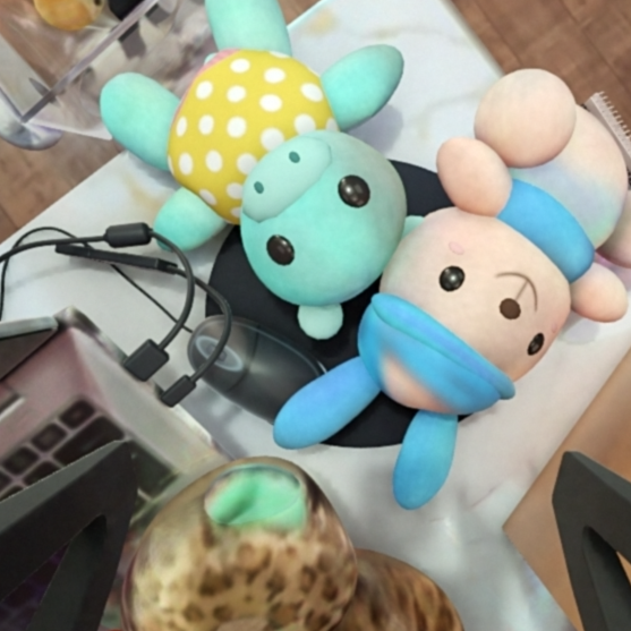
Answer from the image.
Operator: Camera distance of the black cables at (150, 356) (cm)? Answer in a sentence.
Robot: I'd say 25.7cm.
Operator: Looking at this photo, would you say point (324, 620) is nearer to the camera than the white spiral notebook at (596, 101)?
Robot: Yes.
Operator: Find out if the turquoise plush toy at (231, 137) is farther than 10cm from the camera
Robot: Yes.
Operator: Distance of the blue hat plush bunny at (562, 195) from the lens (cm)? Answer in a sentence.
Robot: The blue hat plush bunny at (562, 195) sits about 26.3cm away.
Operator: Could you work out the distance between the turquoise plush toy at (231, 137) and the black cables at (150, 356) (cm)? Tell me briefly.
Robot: About 12.0cm.
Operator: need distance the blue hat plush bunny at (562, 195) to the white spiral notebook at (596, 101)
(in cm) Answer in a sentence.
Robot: They're about 69.0cm apart.
